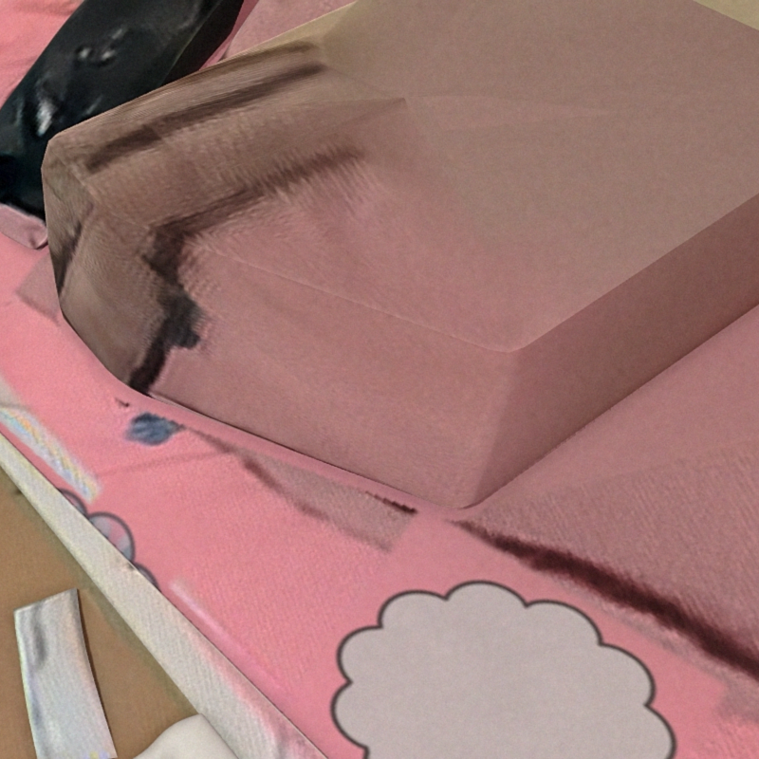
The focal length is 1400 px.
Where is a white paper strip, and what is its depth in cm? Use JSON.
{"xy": [50, 641], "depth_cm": 91.3}
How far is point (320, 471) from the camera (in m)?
1.00
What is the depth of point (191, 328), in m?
0.92
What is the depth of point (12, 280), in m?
1.07
